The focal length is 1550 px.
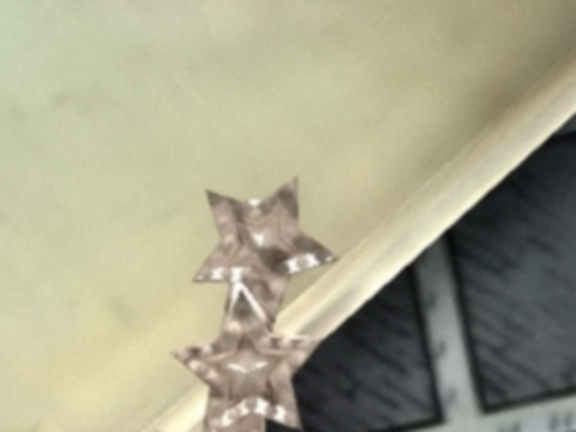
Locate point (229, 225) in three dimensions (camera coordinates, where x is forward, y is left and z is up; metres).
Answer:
(0.158, 0.006, -0.001)

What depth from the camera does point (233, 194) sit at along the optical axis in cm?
21.8

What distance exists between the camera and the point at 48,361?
0.22 m

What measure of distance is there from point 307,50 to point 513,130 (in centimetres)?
3.7

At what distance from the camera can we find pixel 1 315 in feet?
0.72

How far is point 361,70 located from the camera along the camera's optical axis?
0.22m

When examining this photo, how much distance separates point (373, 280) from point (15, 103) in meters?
0.06

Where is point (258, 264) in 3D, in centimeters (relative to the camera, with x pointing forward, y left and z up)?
(15.8, 0.3, -0.5)

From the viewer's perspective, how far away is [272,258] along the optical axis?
0.16m

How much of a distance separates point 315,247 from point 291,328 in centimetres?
4.1

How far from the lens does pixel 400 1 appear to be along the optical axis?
0.713 feet

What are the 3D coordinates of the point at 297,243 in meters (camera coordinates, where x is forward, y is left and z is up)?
(0.158, -0.001, -0.003)

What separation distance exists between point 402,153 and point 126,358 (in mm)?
49

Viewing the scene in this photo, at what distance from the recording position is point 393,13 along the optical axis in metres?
0.22

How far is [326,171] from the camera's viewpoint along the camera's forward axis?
218mm

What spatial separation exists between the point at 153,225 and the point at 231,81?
0.076ft

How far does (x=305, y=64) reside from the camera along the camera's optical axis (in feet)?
0.71
